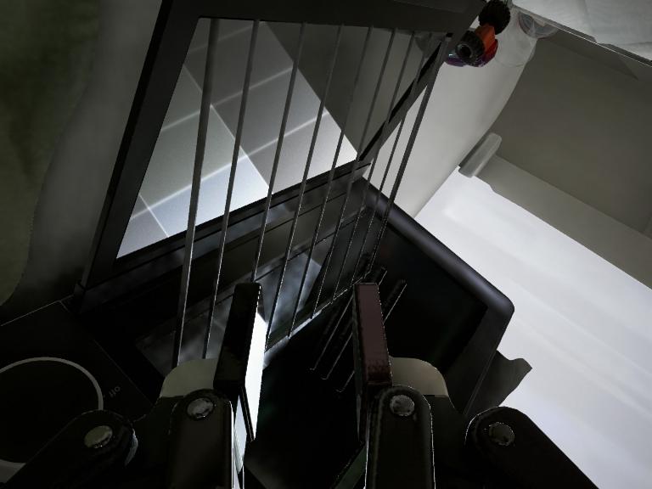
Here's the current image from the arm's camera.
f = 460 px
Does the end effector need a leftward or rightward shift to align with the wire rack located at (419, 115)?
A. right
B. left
A.
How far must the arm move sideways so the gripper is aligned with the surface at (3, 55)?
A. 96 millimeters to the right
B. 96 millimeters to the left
B.
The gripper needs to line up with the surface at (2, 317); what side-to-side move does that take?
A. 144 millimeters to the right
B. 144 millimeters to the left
B.
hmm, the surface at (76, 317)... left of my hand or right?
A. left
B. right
A.
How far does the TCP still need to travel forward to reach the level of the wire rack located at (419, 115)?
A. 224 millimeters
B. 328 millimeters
A.
